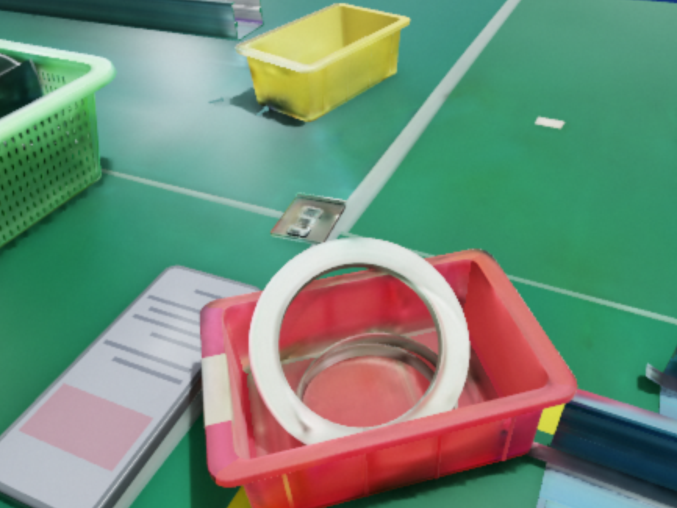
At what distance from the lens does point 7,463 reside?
26.1 centimetres

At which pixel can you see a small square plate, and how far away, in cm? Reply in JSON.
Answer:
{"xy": [307, 218], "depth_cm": 40.1}

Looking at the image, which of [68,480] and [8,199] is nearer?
[68,480]

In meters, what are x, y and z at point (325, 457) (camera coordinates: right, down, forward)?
(-0.005, 0.076, 0.207)

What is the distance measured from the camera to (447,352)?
26.3cm

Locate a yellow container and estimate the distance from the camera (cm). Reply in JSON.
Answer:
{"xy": [290, 64], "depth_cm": 48.5}

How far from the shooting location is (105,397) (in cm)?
28.6

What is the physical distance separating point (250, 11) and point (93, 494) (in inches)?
24.82

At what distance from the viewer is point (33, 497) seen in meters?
0.247

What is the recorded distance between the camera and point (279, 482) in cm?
22.0

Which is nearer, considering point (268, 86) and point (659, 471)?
point (659, 471)

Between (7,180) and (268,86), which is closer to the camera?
(7,180)

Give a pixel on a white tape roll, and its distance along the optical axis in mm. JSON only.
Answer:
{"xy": [286, 286], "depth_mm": 267}

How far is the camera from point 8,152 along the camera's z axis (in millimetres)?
381

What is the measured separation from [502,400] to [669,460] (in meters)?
0.076

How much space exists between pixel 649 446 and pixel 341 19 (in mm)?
519

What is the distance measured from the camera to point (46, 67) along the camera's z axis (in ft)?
1.454

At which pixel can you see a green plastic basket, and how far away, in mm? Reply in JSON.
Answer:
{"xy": [63, 61], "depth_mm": 432}

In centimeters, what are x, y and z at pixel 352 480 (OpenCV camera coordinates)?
(0.6, 9.5, 23.3)

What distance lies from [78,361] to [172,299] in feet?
0.200

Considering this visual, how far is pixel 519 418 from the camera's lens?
23.2 centimetres
